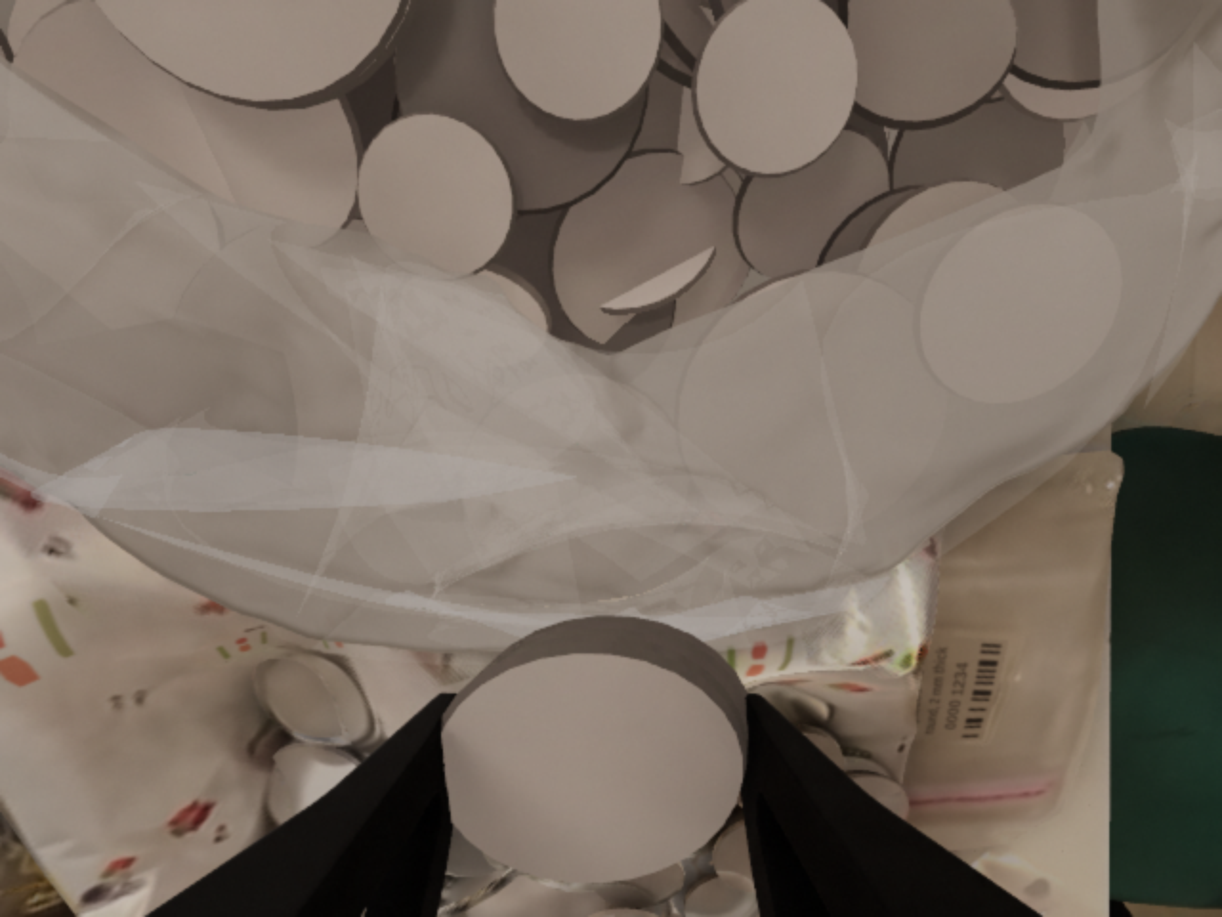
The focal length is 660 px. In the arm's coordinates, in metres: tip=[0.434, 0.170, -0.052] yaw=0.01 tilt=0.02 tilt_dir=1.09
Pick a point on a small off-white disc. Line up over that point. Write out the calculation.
Small off-white disc: pixel (768, 75)
Going straight down, the gripper lands at: (599, 637)
Offset right in the image ~ 0.030 m
Offset up in the image ~ 0.103 m
Image right, in the arm's axes = (cos(yaw), sin(yaw)) = (cos(0.01), sin(0.01)) = (1.000, 0.010)
Image up, in the arm's axes = (-sin(yaw), cos(yaw)) = (-0.010, 1.000)
Move = offset right * image right + offset up * image up = 0.030 * (1.000, 0.010) + 0.103 * (-0.010, 1.000) = (0.029, 0.103) m
Target = tip + move = (0.434, 0.170) + (0.029, 0.103) = (0.463, 0.273) m
Distance to move = sqrt(0.029**2 + 0.103**2) = 0.107 m
Lined up before moving (within 0.02 m)? 0.107 >= 0.02, so no
